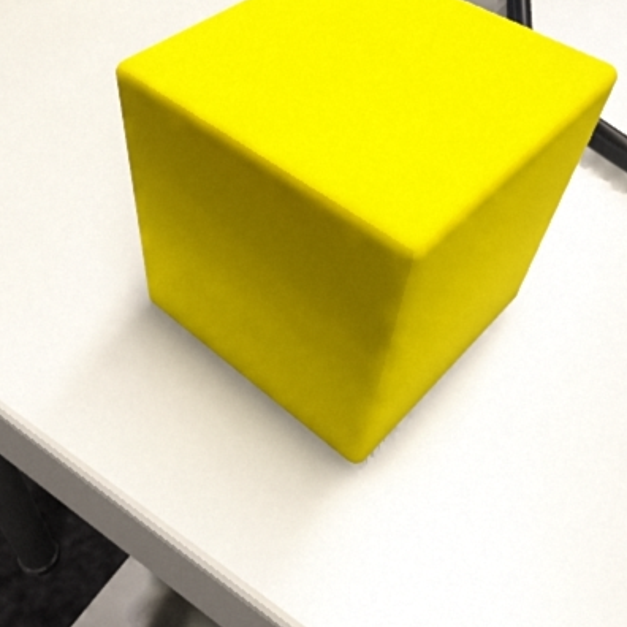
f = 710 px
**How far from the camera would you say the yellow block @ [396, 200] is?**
approximately 8 centimeters

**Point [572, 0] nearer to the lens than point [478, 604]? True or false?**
false

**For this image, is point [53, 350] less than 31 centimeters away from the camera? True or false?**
true

